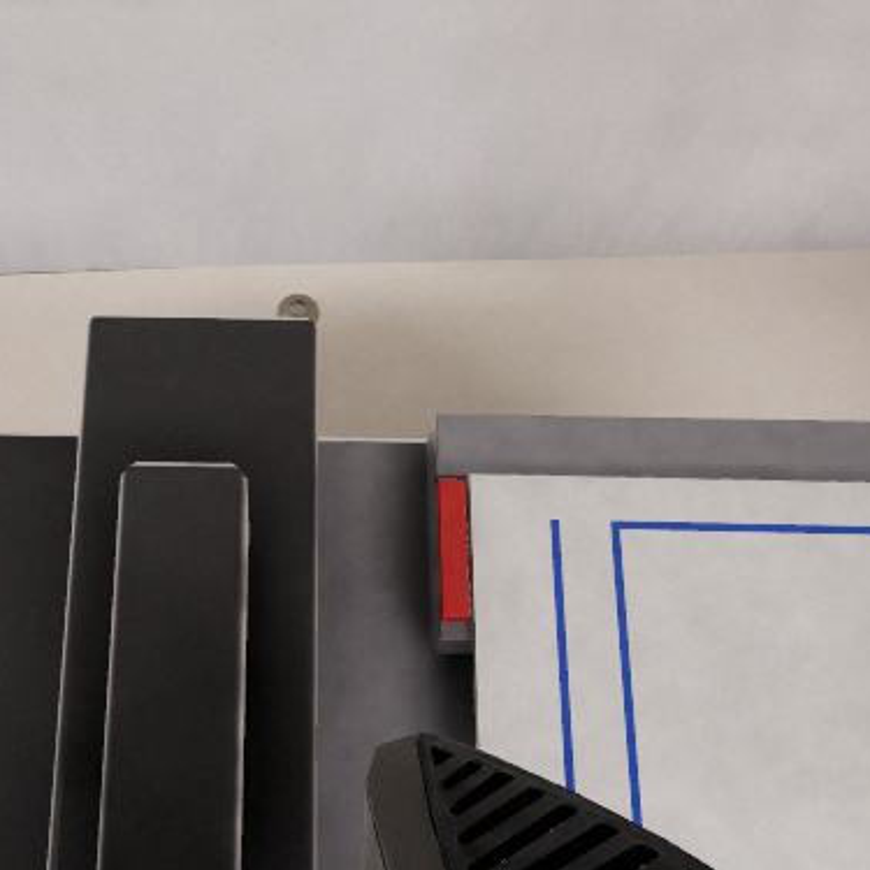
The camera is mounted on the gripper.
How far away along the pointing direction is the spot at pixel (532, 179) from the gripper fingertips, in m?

about 0.248 metres

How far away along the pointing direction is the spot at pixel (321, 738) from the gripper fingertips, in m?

about 0.059 metres

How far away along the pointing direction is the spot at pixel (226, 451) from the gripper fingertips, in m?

about 0.053 metres

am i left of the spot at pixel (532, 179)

yes

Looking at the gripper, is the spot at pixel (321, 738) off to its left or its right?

right

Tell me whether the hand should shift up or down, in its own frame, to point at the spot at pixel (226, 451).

up

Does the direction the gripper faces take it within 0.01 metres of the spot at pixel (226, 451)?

no

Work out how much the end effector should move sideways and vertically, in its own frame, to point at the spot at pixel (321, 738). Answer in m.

right by 0.020 metres; down by 0.021 metres

